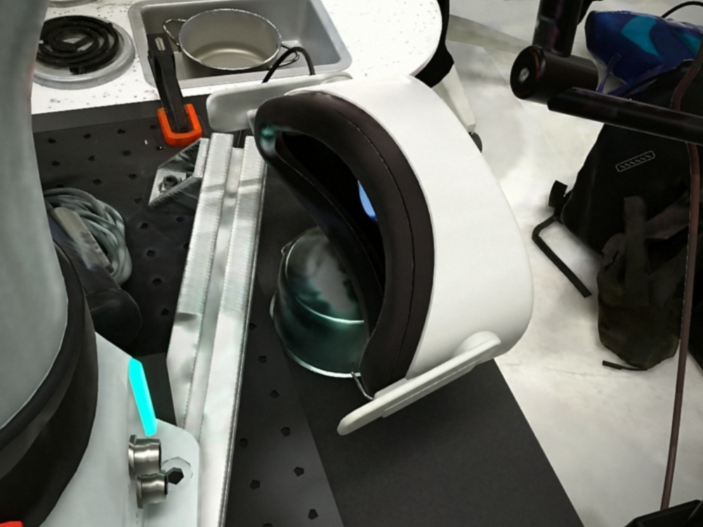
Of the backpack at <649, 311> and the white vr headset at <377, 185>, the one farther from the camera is the backpack.
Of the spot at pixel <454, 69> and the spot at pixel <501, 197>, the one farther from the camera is the spot at pixel <454, 69>.
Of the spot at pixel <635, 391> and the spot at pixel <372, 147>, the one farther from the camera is the spot at pixel <635, 391>.
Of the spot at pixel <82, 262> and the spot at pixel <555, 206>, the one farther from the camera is the spot at pixel <555, 206>.
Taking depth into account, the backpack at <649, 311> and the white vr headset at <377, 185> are 112.5 cm apart.
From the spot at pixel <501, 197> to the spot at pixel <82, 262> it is 23.4 cm.
